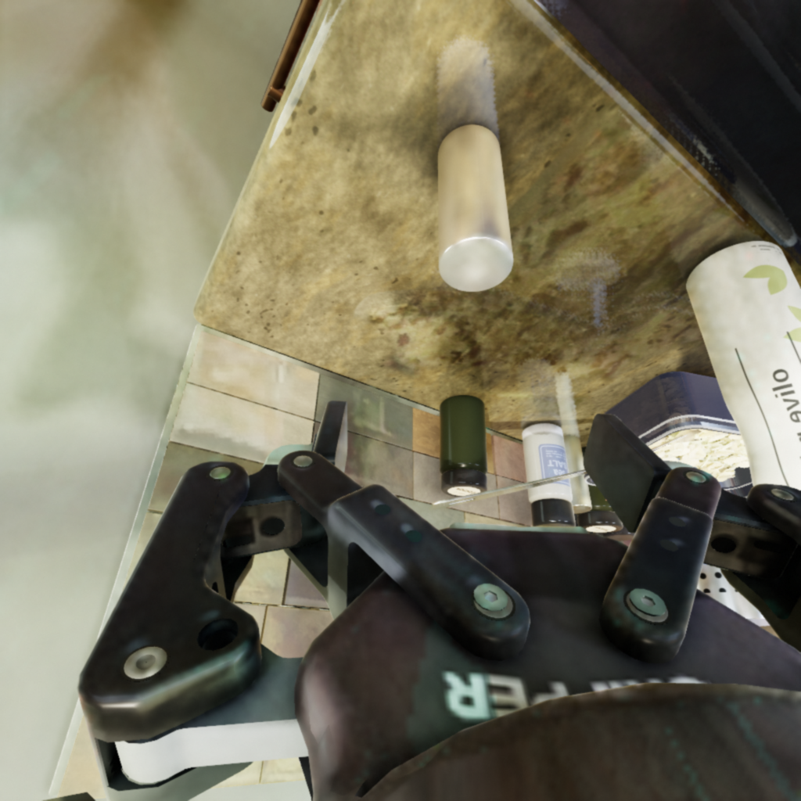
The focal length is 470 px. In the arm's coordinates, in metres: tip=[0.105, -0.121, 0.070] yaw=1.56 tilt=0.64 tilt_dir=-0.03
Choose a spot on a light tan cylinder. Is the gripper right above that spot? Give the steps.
Light tan cylinder: at (472, 206)
Where the gripper would land: (459, 281)
Gap right in the picture ≈ 0.002 m
Gap up in the picture ≈ 0.024 m
Picture right, in the arm's axes = (cos(yaw), sin(yaw)) = (cos(1.56), sin(1.56)) = (0.011, 1.000)
Picture up, in the arm's axes = (-sin(yaw), cos(yaw)) = (-1.000, 0.011)
Move = gap right × picture right + gap up × picture up = 0.002 × (0.011, 1.000) + 0.024 × (-1.000, 0.011) = (-0.024, 0.002) m
Target = tip + move = (0.105, -0.121) + (-0.024, 0.002) = (0.081, -0.119) m
Length of the move = √((-0.024)² + 0.002²) = 0.024 m
Lined up (within 0.02 m)? 0.024 ≥ 0.02, so no
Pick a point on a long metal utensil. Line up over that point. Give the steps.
Long metal utensil: at (499, 490)
Where the gripper would land: (459, 281)
Gap right in the picture ≈ 0.065 m
Gap up in the picture ≈ -0.196 m
Picture right, in the arm's axes = (cos(yaw), sin(yaw)) = (cos(1.56), sin(1.56)) = (0.011, 1.000)
Picture up, in the arm's axes = (-sin(yaw), cos(yaw)) = (-1.000, 0.011)
Move = gap right × picture right + gap up × picture up = 0.065 × (0.011, 1.000) + (-0.196) × (-1.000, 0.011) = (0.197, 0.063) m
Target = tip + move = (0.105, -0.121) + (0.197, 0.063) = (0.302, -0.058) m
Length of the move = √(0.197² + 0.063²) = 0.207 m
Already lined up (within 0.02 m)? 0.207 ≥ 0.02, so no
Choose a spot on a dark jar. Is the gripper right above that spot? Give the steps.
Dark jar: at (466, 440)
Where the gripper would land: (459, 281)
Gap right in the picture ≈ 0.048 m
Gap up in the picture ≈ -0.232 m
Picture right, in the arm's axes = (cos(yaw), sin(yaw)) = (cos(1.56), sin(1.56)) = (0.011, 1.000)
Picture up, in the arm's axes = (-sin(yaw), cos(yaw)) = (-1.000, 0.011)
Move = gap right × picture right + gap up × picture up = 0.048 × (0.011, 1.000) + (-0.232) × (-1.000, 0.011) = (0.233, 0.045) m
Target = tip + move = (0.105, -0.121) + (0.233, 0.045) = (0.338, -0.076) m
Length of the move = √(0.233² + 0.045²) = 0.237 m
Lined up (within 0.02 m)? 0.237 ≥ 0.02, so no
